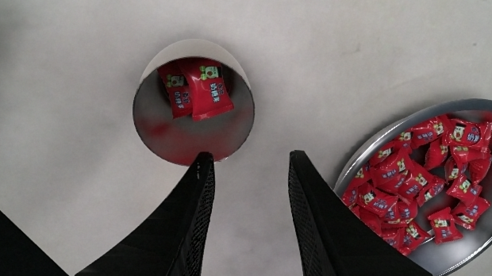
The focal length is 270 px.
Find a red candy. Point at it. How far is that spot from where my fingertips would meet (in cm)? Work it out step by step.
Where the fingertips would meet: at (252, 167), depth ≈ 12.6 cm
Red candy: at (425, 194), depth ≈ 29.1 cm
Ahead = object depth − fingertip depth = 29.1 − 12.6 = 16.5 cm
Right of the fingertips ≈ 18.9 cm
Down from the fingertips ≈ 6.4 cm
Straight-line distance = √(ahead² + right² + down²) = √(16.5² + 18.9² + 6.4²) = 25.9 cm
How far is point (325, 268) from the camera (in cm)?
7.1
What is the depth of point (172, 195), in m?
0.093
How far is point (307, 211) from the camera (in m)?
0.095
